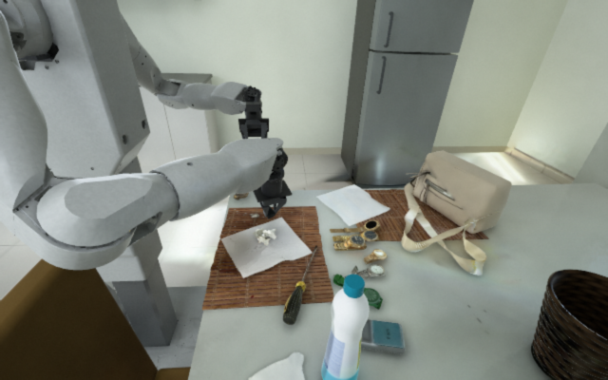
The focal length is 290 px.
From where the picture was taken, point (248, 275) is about 73.8 cm away.
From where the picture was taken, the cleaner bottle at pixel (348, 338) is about 44.8 cm away.
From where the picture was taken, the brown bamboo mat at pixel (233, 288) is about 71.8 cm away.
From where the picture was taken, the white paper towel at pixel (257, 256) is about 81.1 cm away.
